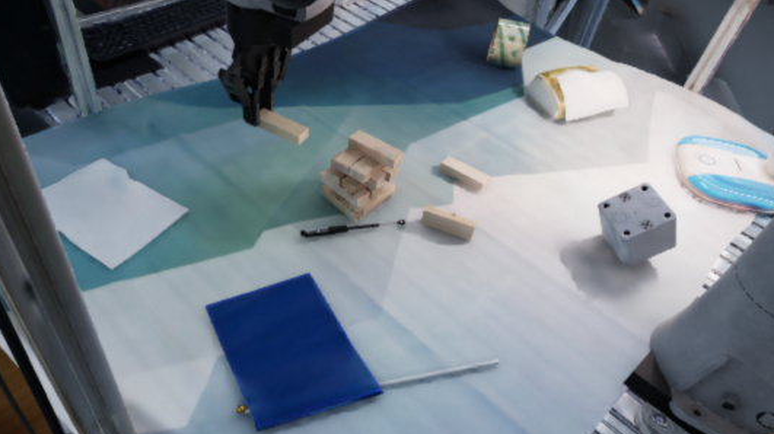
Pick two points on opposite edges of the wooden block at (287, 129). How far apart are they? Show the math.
Real size ≈ 7.1 cm
Opposite edges: (259, 116), (306, 138)
Size in pixels = √((306 - 259)² + (138 - 116)²) = 52 px
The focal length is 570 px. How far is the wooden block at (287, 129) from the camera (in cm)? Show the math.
Distance = focal length · real size / size in pixels = 570 · 7.1 / 52 = 77.8 cm
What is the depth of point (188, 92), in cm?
100.4
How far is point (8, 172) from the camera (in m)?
0.226
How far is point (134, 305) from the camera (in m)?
0.687
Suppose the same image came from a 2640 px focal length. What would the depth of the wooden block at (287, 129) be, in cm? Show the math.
Distance = focal length · real size / size in pixels = 2640 · 7.1 / 52 = 360.5 cm
